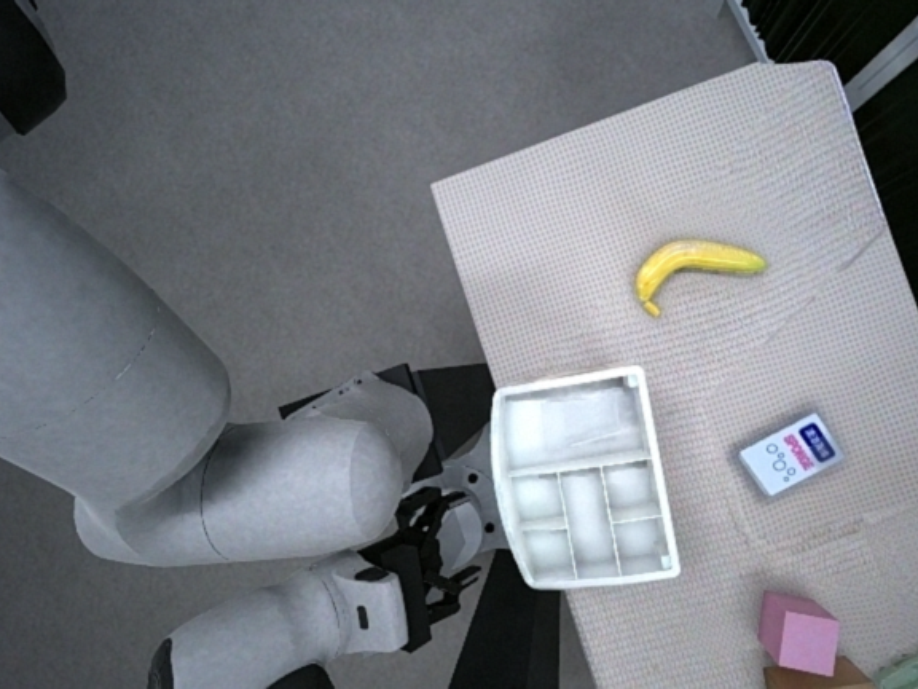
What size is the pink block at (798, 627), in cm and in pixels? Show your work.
Real span ≈ 9.1 cm
Edge pixels: (791, 668), (804, 598)
Apparent span = √((804 − 791)² + (668 − 598)²) = 71 px
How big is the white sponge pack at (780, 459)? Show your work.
Real span ≈ 14.0 cm
Edge pixels: (742, 480), (835, 430)
Apparent span = √((835 − 742)² + (480 − 430)²) = 106 px
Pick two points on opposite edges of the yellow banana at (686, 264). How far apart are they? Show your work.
Real span ≈ 15.1 cm
Edge pixels: (636, 279), (742, 249)
Apparent span = √((742 − 636)² + (279 − 249)²) = 110 px
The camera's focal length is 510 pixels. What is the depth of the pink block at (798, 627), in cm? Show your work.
Depth = focal length × real span / apparent span = 510 × 9.1 / 71 = 65.4 cm
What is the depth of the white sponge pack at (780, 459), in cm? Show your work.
Depth = focal length × real span / apparent span = 510 × 14.0 / 106 = 67.4 cm
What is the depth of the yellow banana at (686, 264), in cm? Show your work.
Depth = focal length × real span / apparent span = 510 × 15.1 / 110 = 70.0 cm
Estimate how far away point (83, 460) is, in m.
0.269
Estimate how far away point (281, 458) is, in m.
0.380
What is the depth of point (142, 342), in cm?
26.9
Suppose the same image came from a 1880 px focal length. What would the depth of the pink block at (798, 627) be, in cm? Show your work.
Depth = focal length × real span / apparent span = 1880 × 9.1 / 71 = 241.0 cm
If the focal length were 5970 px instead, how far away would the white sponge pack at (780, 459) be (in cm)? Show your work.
Depth = focal length × real span / apparent span = 5970 × 14.0 / 106 = 788.5 cm
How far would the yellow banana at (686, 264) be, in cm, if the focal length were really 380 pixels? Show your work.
Depth = focal length × real span / apparent span = 380 × 15.1 / 110 = 52.2 cm
